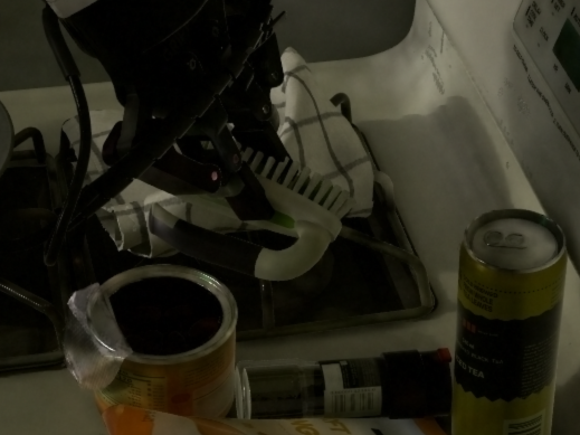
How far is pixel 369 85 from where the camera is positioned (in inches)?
50.89

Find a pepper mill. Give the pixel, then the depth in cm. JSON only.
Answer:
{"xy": [311, 388], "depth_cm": 98.3}

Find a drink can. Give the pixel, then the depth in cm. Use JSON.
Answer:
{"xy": [526, 329], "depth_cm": 91.7}

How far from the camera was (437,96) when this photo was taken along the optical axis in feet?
4.123

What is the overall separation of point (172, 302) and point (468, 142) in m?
0.276

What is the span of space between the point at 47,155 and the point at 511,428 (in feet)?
1.358

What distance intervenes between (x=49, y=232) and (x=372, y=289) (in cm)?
40.7

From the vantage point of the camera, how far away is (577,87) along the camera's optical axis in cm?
93.5

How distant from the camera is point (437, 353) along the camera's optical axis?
100.4cm

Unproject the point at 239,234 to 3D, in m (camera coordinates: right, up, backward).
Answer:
(-0.033, -0.011, -1.133)

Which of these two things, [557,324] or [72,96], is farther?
[72,96]

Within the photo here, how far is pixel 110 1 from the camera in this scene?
0.784m

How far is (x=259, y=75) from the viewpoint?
88.3 cm

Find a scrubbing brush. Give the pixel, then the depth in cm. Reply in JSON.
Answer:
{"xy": [316, 227], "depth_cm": 87.8}

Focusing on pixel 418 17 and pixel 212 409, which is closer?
pixel 212 409

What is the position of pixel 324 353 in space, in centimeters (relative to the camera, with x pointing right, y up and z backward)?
(2.1, -8.3, -106.2)

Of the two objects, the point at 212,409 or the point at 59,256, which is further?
the point at 59,256

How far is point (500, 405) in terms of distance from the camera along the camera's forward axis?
0.950m

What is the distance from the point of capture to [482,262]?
0.901 metres

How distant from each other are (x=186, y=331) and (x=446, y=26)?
0.259m
